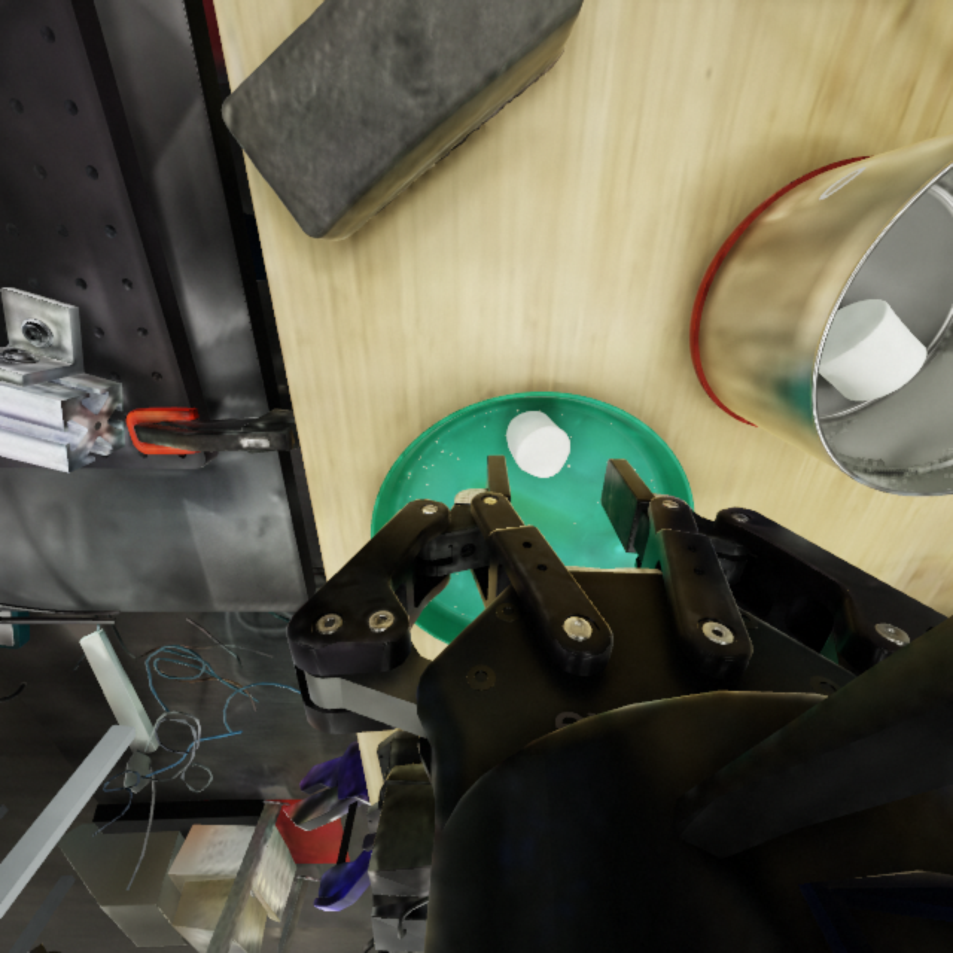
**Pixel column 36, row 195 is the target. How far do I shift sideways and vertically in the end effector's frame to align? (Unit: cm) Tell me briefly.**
Go 25.7 cm to the left and 11.4 cm up.

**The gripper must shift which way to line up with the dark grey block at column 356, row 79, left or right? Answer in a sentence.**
Relative to the end effector, the dark grey block at column 356, row 79 falls on the left.

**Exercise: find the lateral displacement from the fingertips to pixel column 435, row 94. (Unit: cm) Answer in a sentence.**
With respect to the gripper tips, the lateral displacement of pixel column 435, row 94 is 4.7 cm to the left.

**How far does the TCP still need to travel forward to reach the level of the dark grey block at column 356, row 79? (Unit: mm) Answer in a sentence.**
Along the tool axis, the dark grey block at column 356, row 79 sits beyond the tool tip by 27 mm.

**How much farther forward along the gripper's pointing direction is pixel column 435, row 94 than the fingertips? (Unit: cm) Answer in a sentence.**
Along the tool axis, pixel column 435, row 94 sits beyond the tool tip by 2.8 cm.

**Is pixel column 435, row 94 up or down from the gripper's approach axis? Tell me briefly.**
Move the gripper up.

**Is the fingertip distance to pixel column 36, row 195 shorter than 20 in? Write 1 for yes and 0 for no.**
1

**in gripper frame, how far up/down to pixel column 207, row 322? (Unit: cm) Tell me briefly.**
Move 5.2 cm up.

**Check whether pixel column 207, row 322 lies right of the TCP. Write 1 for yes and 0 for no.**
0

